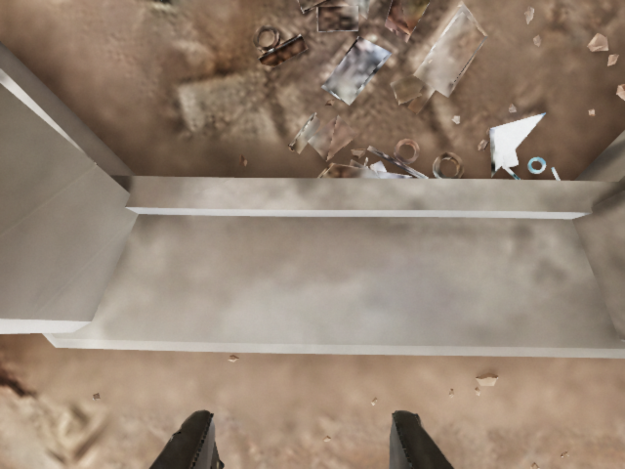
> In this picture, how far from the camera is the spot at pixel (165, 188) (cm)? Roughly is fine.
About 14 centimetres.
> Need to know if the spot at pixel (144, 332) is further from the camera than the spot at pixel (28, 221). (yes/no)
Yes.
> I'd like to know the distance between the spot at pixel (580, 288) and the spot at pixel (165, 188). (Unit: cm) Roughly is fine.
About 14 centimetres.
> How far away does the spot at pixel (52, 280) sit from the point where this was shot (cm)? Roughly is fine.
About 12 centimetres.
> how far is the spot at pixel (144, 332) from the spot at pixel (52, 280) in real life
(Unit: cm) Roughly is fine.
About 4 centimetres.
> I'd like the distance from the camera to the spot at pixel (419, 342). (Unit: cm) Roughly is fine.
About 15 centimetres.
